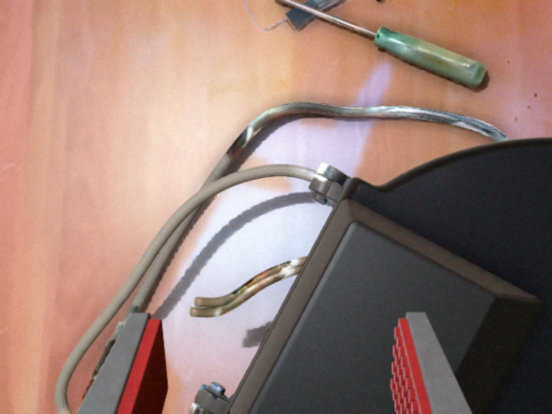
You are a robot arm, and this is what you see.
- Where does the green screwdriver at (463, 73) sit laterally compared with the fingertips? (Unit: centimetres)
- right: 10.9 centimeters
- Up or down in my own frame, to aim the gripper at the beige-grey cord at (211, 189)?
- down
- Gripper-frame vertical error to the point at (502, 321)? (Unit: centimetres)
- down: 6.6 centimeters
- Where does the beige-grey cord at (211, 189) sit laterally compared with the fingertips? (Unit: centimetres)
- left: 4.4 centimeters
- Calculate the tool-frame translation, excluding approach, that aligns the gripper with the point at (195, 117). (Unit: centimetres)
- left: 6.2 centimeters and down: 3.1 centimeters
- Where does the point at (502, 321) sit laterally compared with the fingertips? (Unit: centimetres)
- right: 9.5 centimeters
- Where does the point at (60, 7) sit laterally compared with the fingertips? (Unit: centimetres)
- left: 15.8 centimeters
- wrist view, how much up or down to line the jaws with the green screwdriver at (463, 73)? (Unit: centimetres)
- up: 0.2 centimeters
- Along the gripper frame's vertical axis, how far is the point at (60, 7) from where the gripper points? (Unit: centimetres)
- up: 3.2 centimeters
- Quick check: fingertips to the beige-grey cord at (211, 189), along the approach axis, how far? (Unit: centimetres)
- 22.8 centimeters
